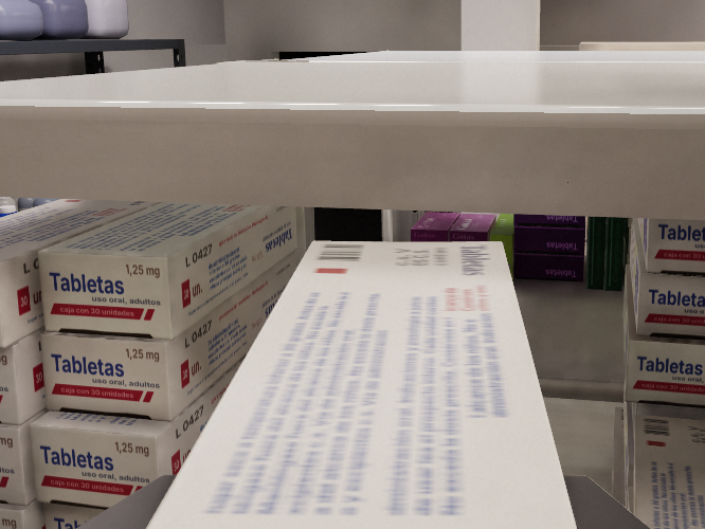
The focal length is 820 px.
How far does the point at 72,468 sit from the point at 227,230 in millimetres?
86

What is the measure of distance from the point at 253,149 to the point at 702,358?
7.75 inches

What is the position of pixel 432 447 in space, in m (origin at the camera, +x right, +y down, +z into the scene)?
(0.010, 0.021, 0.098)

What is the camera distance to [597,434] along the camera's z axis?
0.455 meters

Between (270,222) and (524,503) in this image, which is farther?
(270,222)

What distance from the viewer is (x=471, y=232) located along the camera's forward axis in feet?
2.479

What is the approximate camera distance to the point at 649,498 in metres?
0.253

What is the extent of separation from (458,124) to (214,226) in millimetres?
123

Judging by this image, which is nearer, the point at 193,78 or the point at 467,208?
the point at 467,208

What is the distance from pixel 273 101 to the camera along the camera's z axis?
20.7 centimetres

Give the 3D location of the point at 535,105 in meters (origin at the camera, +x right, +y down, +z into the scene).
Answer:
(0.043, -0.037, 0.185)

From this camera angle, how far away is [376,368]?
4.69 inches

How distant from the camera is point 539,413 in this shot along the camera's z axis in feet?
0.340

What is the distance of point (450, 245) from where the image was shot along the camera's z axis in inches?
7.01

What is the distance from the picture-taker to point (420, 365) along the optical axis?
0.119 metres

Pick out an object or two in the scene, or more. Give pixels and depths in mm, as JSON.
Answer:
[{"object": "white medicine carton", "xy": [223, 244], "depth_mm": 284}]

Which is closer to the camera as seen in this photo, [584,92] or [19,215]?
[584,92]

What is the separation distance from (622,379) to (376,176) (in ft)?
1.266
